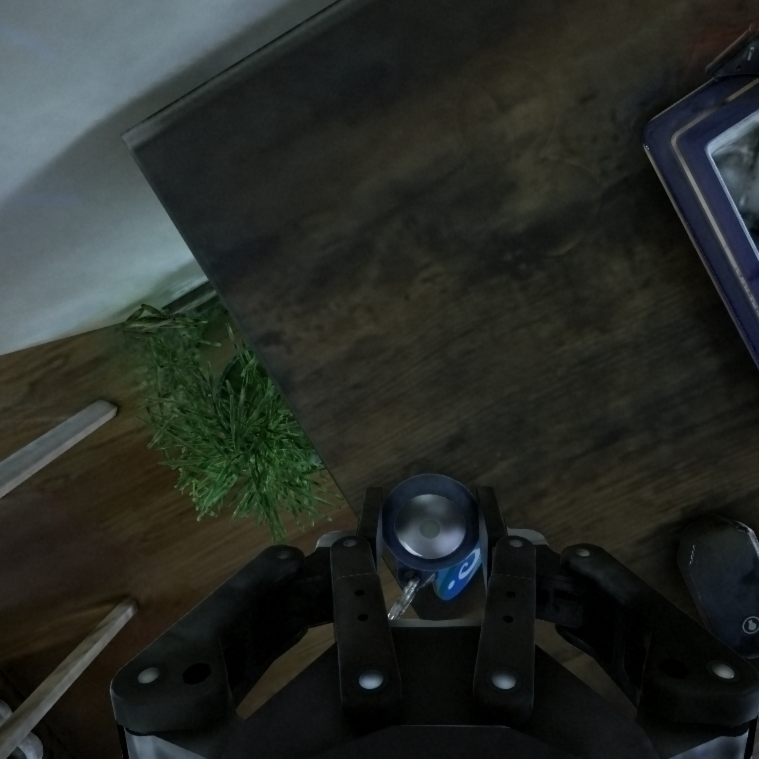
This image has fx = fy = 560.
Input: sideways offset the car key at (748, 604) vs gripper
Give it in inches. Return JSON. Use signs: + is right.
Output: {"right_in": 5.6}
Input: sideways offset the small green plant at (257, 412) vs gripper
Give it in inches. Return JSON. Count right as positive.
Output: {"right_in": -7.0}
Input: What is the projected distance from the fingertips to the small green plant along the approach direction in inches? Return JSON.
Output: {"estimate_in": 14.7}
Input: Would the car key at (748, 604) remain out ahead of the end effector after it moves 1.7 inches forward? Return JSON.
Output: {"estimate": false}
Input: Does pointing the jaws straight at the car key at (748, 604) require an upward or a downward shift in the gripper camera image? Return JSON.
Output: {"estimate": "down"}
